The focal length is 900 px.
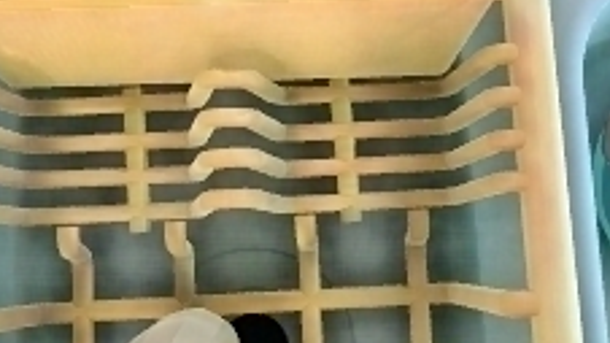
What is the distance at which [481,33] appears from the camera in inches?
8.02

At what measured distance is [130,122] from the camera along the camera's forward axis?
0.679ft

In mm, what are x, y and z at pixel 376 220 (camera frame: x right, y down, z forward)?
(18, 12, 225)

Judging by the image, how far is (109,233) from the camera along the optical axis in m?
0.226

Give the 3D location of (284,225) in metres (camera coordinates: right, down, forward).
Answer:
(-0.005, 0.013, 0.225)

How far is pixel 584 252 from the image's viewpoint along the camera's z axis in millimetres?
170

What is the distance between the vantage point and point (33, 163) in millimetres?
228

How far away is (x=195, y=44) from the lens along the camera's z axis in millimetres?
187

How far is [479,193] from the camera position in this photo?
17.6 cm

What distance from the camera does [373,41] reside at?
0.615 feet

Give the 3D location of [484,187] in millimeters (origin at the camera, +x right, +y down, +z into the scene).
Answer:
(34, 3, 171)

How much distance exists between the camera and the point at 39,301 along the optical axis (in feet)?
0.740
